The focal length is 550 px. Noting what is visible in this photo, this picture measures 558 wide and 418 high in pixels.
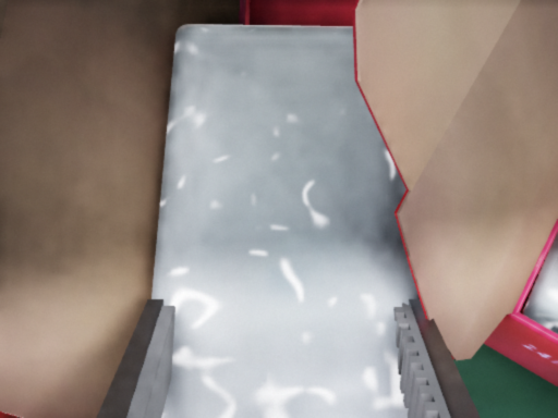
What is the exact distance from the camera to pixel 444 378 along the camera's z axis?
4.02 inches

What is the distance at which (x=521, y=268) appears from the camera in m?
0.148

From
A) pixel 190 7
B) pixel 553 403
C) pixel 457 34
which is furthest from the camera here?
pixel 553 403

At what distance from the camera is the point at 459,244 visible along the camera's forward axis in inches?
4.69

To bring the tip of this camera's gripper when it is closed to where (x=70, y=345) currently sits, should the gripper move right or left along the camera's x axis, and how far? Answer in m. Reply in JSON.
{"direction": "left", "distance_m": 0.045}

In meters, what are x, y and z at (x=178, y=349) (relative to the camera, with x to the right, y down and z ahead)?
(-0.022, 0.031, 0.120)

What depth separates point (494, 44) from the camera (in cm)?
11.0

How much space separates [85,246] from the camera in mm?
121

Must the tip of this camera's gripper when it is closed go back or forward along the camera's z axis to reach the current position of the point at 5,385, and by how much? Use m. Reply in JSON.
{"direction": "back", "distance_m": 0.024}

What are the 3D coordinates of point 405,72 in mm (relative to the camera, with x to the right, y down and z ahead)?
(20, -22, 88)

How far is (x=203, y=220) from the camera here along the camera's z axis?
0.129 meters

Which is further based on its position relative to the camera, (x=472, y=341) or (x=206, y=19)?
(x=206, y=19)

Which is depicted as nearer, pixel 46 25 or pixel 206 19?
pixel 46 25

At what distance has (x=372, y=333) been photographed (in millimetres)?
120

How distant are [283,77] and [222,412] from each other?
0.082 meters

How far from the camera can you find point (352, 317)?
4.76 inches

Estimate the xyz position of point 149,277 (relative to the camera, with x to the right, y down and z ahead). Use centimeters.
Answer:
(-3.1, 1.7, 13.3)

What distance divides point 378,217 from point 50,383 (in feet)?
0.259

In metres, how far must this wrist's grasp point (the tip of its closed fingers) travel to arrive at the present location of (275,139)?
0.045

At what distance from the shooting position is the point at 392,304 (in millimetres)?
123

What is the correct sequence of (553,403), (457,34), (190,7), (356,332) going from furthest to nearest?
(553,403), (190,7), (356,332), (457,34)

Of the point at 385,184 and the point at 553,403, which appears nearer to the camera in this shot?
the point at 385,184

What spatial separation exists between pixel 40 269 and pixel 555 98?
12.8cm

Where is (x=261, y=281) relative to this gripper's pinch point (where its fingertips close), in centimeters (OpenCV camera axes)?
(-0.6, -1.0, -0.3)

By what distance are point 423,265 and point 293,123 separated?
4.9 cm

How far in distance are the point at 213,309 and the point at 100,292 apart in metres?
0.025
